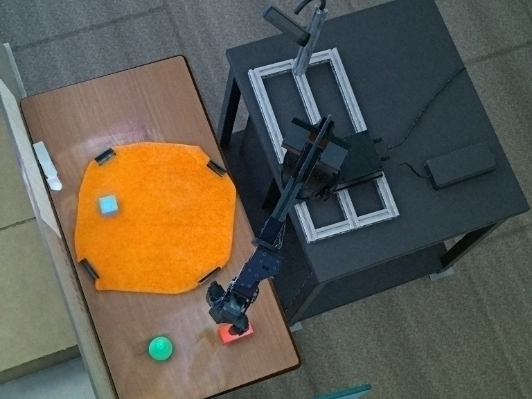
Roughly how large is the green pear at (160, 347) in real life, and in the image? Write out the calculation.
Actual span ~ 4.0 cm
Opposite edges: (160, 337), (160, 360)
Span in the image = 360 - 337 = 23 px
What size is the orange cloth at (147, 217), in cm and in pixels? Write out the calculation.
Actual span ~ 29.5 cm
Opposite edges: (77, 213), (233, 222)
Span in the image = sqrt((233 - 77)**2 + (222 - 213)**2) = 156 px
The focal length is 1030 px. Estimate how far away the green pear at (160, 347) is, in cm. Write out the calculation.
Depth = focal length * actual span / span in the image = 1030 * 4.0 / 23 = 179.1 cm
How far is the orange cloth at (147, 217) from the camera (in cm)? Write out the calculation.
Depth = focal length * actual span / span in the image = 1030 * 29.5 / 156 = 194.8 cm
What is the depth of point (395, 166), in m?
2.038
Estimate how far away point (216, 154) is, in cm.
200.9
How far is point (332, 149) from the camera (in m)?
1.655
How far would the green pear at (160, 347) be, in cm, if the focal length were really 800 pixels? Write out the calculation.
Depth = focal length * actual span / span in the image = 800 * 4.0 / 23 = 139.1 cm
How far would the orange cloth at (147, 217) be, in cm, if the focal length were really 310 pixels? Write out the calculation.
Depth = focal length * actual span / span in the image = 310 * 29.5 / 156 = 58.6 cm
